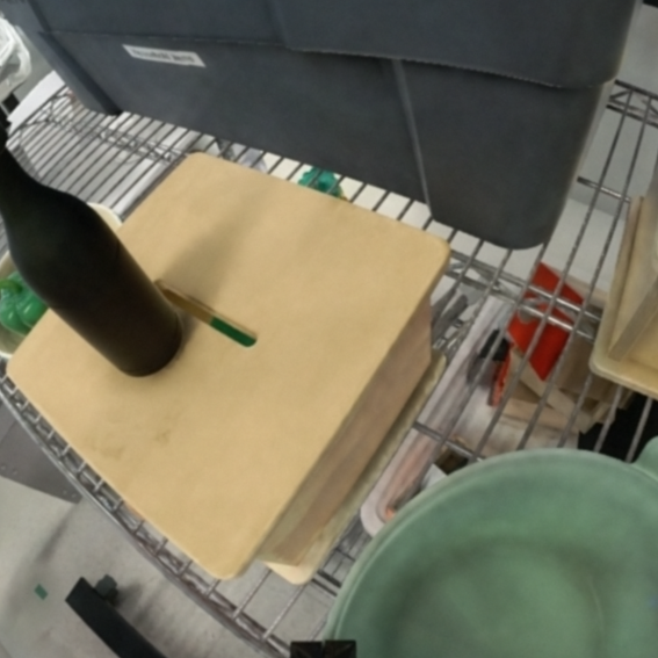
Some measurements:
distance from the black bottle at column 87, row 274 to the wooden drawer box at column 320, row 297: 8.6 centimetres.
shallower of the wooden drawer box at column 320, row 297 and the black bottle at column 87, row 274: The black bottle.
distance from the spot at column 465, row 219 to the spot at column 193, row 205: 17.1 centimetres.
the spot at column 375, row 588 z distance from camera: 13.7 centimetres.
